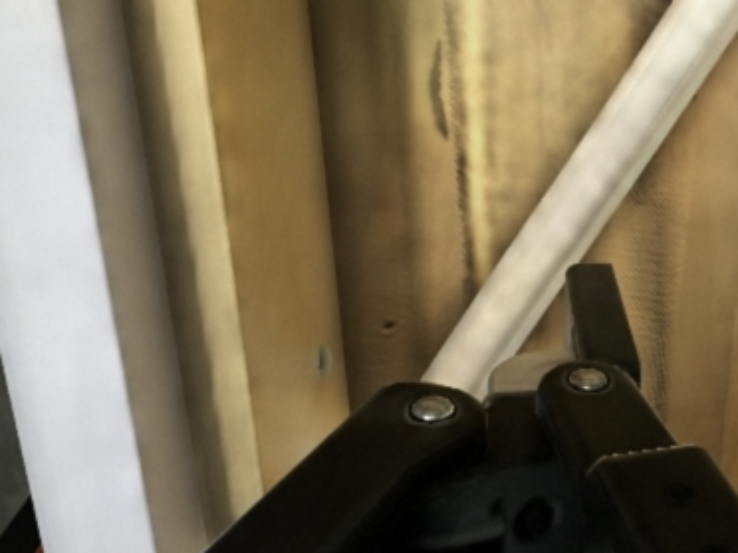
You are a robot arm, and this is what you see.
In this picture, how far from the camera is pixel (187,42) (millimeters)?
182 mm.
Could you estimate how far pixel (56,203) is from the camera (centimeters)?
17.4 cm.
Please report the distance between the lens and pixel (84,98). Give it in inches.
6.7 in.
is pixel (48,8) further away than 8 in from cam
Nope.
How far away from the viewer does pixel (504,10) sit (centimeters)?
25.0 cm.
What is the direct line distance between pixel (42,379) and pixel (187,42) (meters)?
0.059 m.
